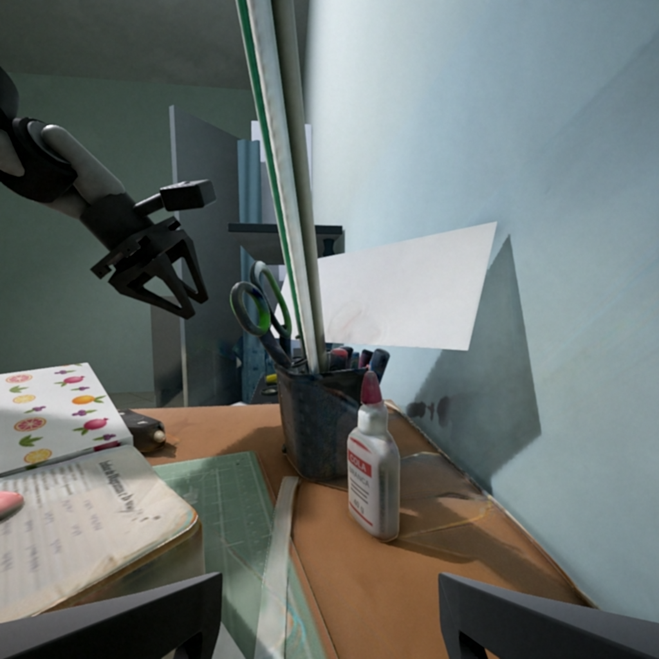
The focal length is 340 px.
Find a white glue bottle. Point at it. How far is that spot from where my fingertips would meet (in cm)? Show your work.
Where the fingertips would meet: pixel (330, 598), depth: about 9.4 cm
White glue bottle: pixel (382, 480), depth: about 22.3 cm
Forward = object depth - fingertip depth = 22.3 - 9.4 = 12.9 cm
Right of the fingertips: about 3.4 cm
Down from the fingertips: about 2.4 cm
Distance = sqrt(forward^2 + right^2 + down^2) = sqrt(12.9^2 + 3.4^2 + 2.4^2) = 13.6 cm
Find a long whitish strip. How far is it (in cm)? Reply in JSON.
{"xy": [275, 646], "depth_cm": 15.7}
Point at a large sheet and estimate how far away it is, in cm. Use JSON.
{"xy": [378, 286], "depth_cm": 33.0}
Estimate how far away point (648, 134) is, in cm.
15.7
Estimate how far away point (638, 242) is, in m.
0.162
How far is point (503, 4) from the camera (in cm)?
25.8
